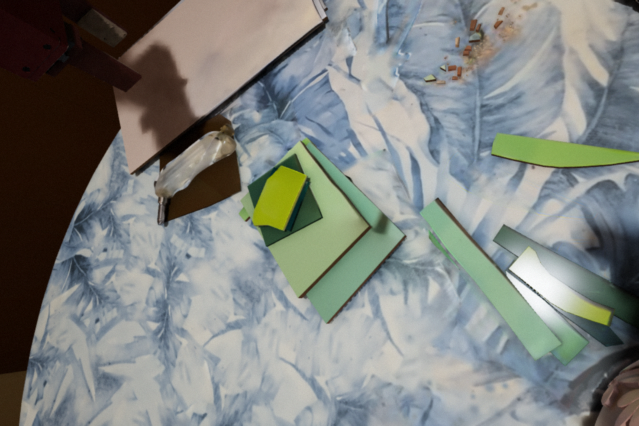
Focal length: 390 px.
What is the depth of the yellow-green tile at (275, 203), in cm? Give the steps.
True size ≈ 6.3 cm
Edge pixels: (266, 225), (291, 169)
Apparent size = √((291 - 266)² + (225 - 169)²) = 61 px
Depth = focal length · true size / apparent size = 390 · 6.3 / 61 = 40.3 cm
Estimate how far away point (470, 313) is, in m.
0.333
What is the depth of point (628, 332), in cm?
28.4
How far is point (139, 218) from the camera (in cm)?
54.2
